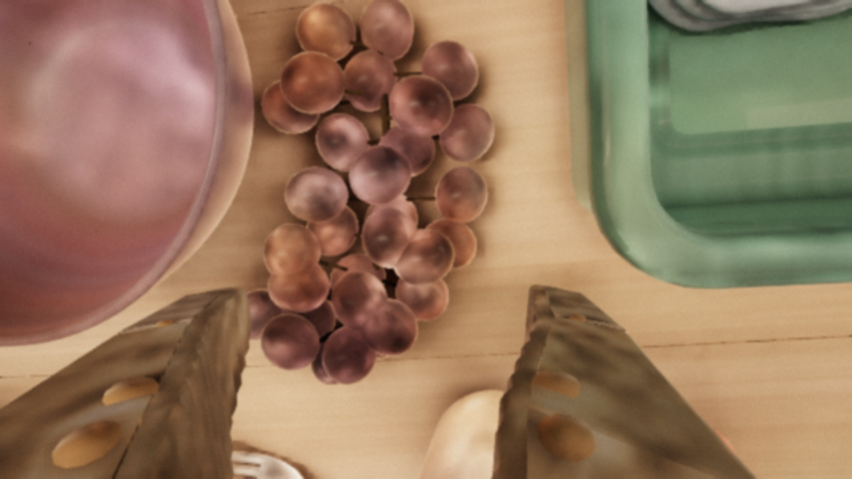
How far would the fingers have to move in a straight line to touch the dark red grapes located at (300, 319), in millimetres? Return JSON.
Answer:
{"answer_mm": 45}
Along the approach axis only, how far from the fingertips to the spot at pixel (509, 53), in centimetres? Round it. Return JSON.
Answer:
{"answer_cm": 6}
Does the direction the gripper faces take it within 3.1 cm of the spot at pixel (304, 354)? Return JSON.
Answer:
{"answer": false}
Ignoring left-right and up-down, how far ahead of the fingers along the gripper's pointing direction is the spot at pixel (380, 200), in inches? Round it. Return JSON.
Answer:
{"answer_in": 1}
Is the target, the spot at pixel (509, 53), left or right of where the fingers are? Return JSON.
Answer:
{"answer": "right"}
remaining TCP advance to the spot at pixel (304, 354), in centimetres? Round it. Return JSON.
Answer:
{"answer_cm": 1}
